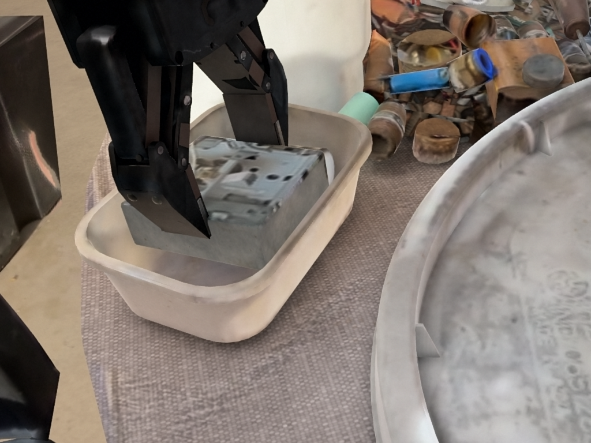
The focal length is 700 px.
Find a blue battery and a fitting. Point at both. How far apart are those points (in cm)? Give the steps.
Blue battery: at (403, 85), depth ≈ 42.7 cm
Fitting: at (467, 68), depth ≈ 42.0 cm
Offset across the image ≈ 3.8 cm
Depth offset = 42.7 − 42.0 = 0.7 cm
Straight-line distance = √(offset across the image² + depth offset²) = √(3.8² + 0.7²) = 3.9 cm
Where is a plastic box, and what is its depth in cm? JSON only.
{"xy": [257, 300], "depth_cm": 30.1}
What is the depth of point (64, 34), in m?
0.29
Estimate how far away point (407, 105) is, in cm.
44.8
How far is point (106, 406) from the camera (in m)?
0.30
